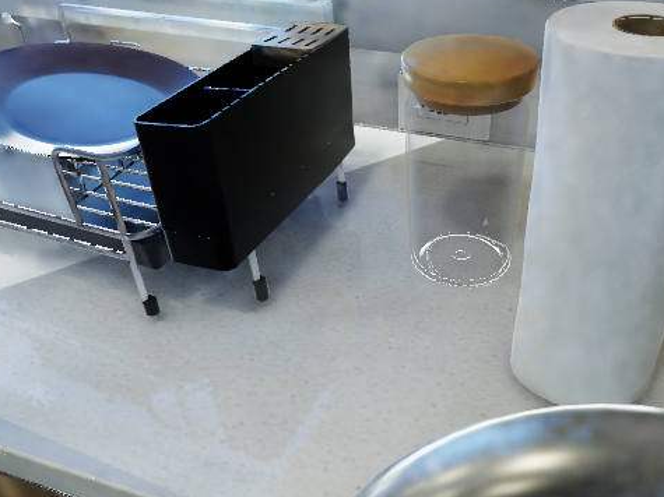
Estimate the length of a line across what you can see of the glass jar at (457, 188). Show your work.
True span ≈ 10.5 cm
Opposite edges: (407, 187), (519, 191)
Apparent span = sqrt((519 - 407)^2 + (191 - 187)^2) = 112 px
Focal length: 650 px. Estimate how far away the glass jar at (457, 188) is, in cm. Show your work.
Distance = focal length * true span / apparent span = 650 * 10.5 / 112 = 60.9 cm
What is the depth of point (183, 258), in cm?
56.4
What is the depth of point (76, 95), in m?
0.662
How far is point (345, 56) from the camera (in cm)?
68.1
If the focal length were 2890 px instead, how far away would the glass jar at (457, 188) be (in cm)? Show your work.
Distance = focal length * true span / apparent span = 2890 * 10.5 / 112 = 270.9 cm
